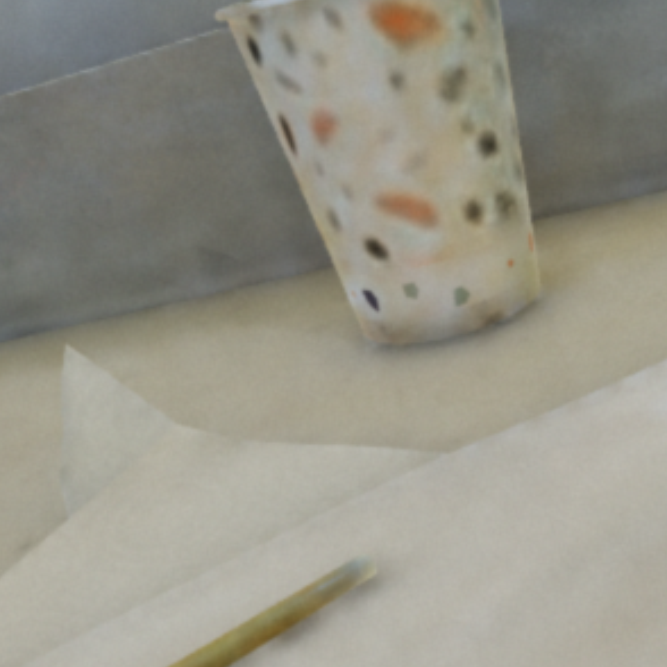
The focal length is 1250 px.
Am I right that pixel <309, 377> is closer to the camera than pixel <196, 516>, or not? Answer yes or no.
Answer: No
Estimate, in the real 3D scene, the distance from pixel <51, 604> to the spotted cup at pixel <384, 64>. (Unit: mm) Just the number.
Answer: 171
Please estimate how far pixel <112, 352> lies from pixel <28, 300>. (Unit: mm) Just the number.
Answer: 81
